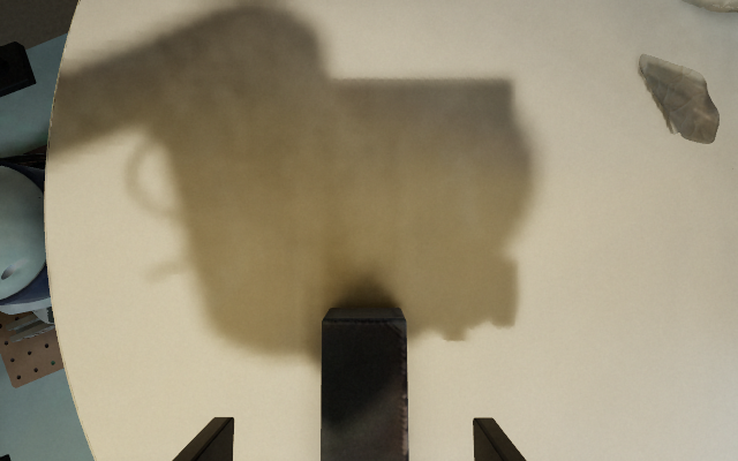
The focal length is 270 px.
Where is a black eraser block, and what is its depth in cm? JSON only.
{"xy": [376, 352], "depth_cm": 15.1}
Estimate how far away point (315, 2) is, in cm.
19.1
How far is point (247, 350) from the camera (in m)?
0.180
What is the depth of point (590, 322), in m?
0.179
